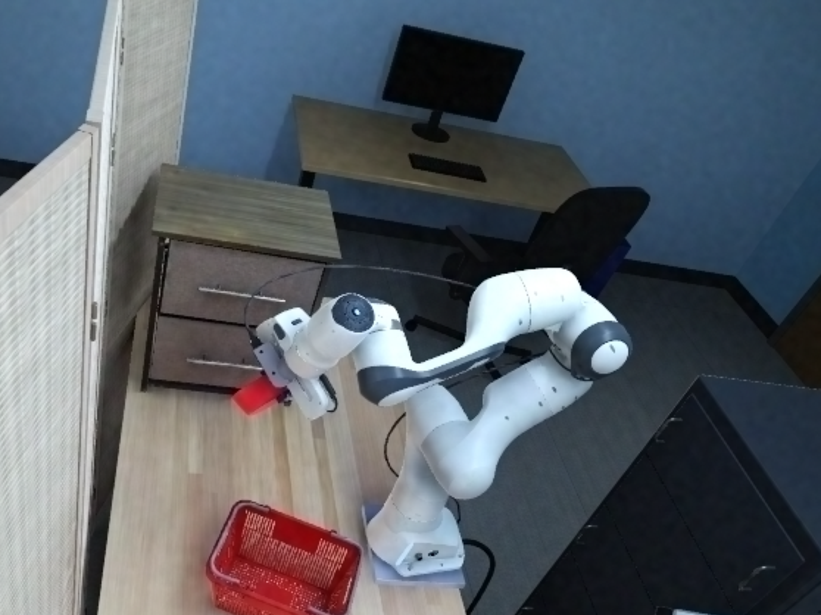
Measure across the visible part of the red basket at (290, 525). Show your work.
Real size ≈ 27.9 cm
Edges: (215, 544), (353, 599)
Size in pixels = sqrt((353 - 215)^2 + (599 - 544)^2) = 149 px
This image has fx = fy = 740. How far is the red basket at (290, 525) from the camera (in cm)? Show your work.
Depth = focal length * real size / size in pixels = 740 * 27.9 / 149 = 138.6 cm
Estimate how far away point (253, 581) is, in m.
1.52
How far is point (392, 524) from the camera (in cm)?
155.6
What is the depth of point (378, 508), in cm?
171.8
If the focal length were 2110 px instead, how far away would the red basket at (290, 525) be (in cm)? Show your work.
Depth = focal length * real size / size in pixels = 2110 * 27.9 / 149 = 395.1 cm
